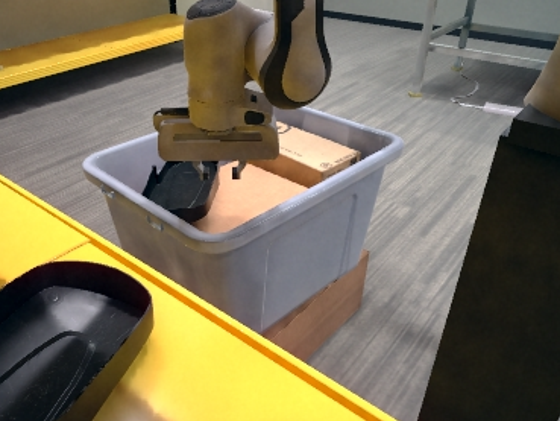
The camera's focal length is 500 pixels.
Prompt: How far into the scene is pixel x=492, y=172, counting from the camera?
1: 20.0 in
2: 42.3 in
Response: 1

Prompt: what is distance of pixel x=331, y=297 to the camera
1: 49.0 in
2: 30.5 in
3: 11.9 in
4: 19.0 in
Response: 1

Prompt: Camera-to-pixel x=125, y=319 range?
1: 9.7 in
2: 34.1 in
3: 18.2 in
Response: 3

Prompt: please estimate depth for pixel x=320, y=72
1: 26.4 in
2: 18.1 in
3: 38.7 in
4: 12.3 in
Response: 1

